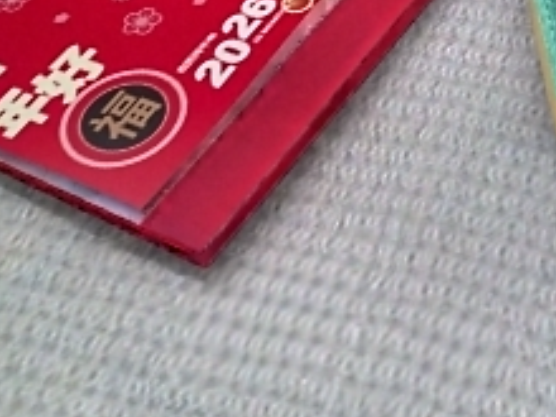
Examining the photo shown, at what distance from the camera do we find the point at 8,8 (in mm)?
530

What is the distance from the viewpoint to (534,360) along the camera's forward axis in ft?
1.29

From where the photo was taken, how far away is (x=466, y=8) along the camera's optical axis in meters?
0.50

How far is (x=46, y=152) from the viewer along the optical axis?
468mm

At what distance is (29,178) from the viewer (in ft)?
1.57

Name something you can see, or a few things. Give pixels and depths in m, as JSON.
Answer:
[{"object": "red desk calendar", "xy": [97, 107], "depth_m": 0.476}]

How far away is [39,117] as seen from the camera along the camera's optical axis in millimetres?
481

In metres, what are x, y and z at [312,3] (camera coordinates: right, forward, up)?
(0.014, 0.488, 0.083)

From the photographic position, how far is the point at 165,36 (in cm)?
49.3

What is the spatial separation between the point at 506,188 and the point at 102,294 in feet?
0.49

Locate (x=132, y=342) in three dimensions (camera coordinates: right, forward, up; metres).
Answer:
(-0.049, 0.433, -0.046)

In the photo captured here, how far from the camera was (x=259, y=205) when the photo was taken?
0.45m
